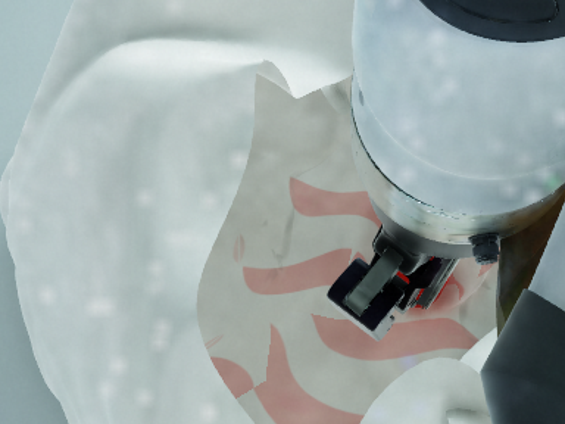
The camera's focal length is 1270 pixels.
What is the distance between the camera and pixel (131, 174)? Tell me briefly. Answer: Depth: 0.537 meters.
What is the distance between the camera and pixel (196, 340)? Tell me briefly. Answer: Depth: 0.506 meters.
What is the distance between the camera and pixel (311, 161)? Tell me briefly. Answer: Depth: 0.756 meters.
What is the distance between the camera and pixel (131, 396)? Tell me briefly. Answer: Depth: 0.520 meters.
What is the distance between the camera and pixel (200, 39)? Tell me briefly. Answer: Depth: 0.603 meters.
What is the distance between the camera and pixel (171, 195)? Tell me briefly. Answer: Depth: 0.527 meters.
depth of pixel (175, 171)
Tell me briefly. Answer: The camera is 0.529 meters from pixel (175, 171).
